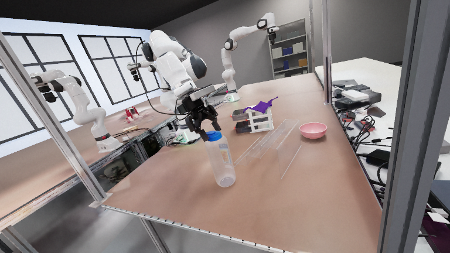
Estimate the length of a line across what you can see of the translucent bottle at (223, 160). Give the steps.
Actual size ≈ 9.0 cm
Edge pixels: (210, 165), (231, 158)
Size in pixels = √((231 - 210)² + (165 - 158)²) = 22 px
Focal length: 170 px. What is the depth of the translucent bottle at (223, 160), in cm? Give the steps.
Distance from the camera = focal length × actual size / size in pixels = 170 × 9.0 / 22 = 69.5 cm
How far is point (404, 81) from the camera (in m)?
0.241
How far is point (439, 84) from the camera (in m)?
0.216
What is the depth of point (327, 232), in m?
0.468
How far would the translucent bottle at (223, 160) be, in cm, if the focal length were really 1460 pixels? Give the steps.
Distance from the camera = focal length × actual size / size in pixels = 1460 × 9.0 / 22 = 597.3 cm
